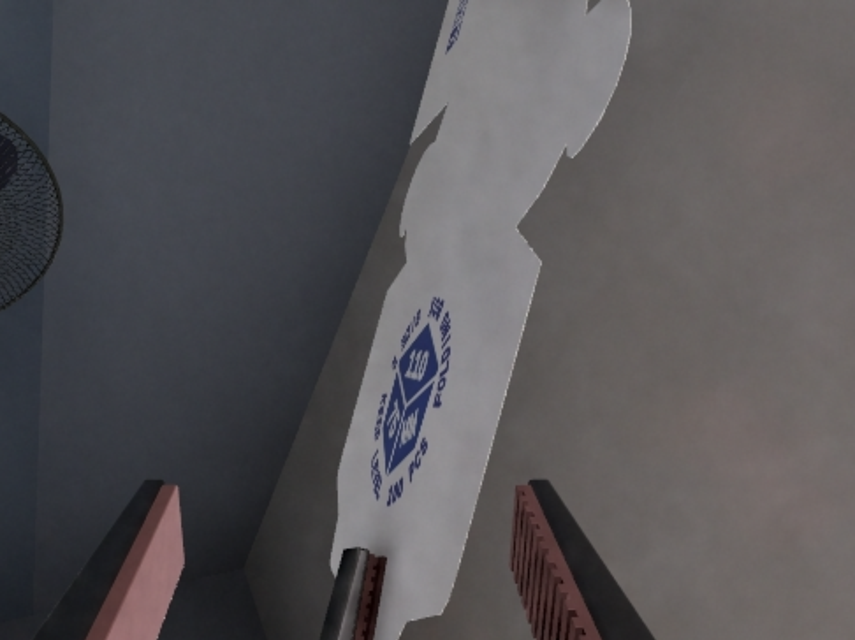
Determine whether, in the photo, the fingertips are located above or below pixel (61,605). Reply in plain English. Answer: In the photo, the fingertips are above pixel (61,605).
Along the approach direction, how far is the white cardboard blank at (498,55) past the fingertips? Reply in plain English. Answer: Counting only the direction the gripper points, the white cardboard blank is ahead of the jaw tips by 150 mm.
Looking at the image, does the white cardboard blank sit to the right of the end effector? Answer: Yep
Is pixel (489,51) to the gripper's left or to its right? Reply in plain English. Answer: Pixel (489,51) lies to the gripper's right.
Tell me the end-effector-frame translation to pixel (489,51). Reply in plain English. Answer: The hand-frame displacement from the fingertips to pixel (489,51) is 54 mm right, 102 mm up and 165 mm forward.
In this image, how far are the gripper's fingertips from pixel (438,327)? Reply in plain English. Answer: The distance separating pixel (438,327) from the fingertips is 105 mm.
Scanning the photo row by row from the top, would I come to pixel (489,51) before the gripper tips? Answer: Yep.
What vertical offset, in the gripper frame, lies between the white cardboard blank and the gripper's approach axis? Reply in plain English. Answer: In the end effector frame, the vertical misalignment between the approach axis and the white cardboard blank is 100 mm up.
